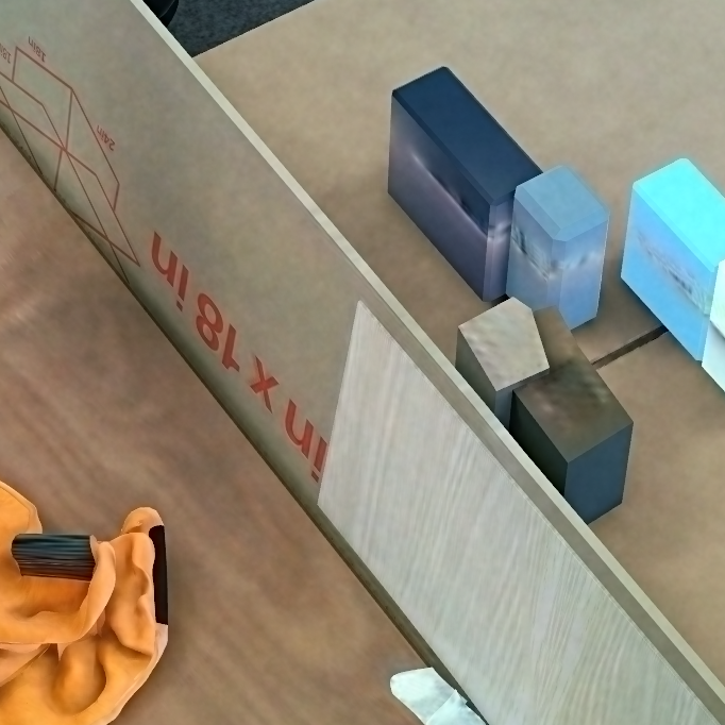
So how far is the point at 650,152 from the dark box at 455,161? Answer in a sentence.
The point at 650,152 and the dark box at 455,161 sit about 0.4 feet from each other.
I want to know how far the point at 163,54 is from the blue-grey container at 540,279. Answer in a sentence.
The blue-grey container at 540,279 lies at a distance from the point at 163,54 of about 0.7 feet.
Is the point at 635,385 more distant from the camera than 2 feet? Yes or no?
yes
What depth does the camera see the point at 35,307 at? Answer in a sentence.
In camera coordinates, the point at 35,307 has a depth of 5.2 feet.
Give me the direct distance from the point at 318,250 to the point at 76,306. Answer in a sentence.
A straight line from the point at 318,250 to the point at 76,306 would be 0.7 feet long.
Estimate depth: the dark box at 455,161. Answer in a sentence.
The dark box at 455,161 lies at roughly 4.7 feet from the camera.
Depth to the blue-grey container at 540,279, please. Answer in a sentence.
From the lens, the blue-grey container at 540,279 is about 4.7 feet away.
